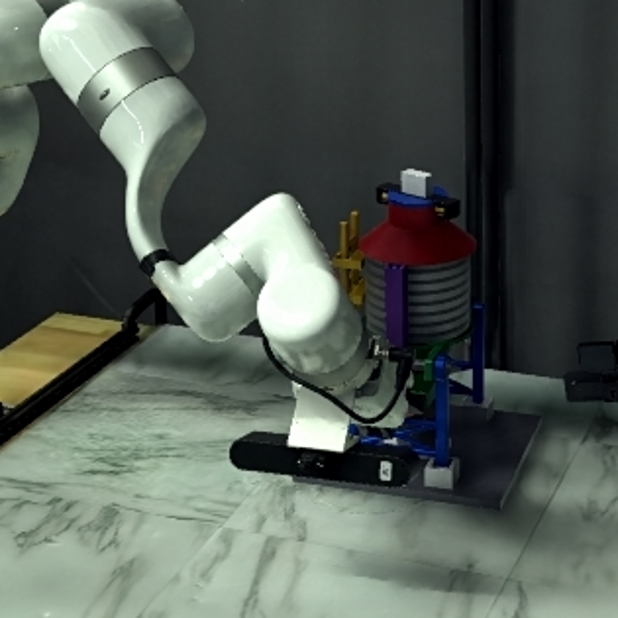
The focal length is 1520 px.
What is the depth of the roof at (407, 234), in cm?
161.9
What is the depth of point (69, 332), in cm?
203.8
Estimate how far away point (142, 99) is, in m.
1.337
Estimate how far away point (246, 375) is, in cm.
190.2
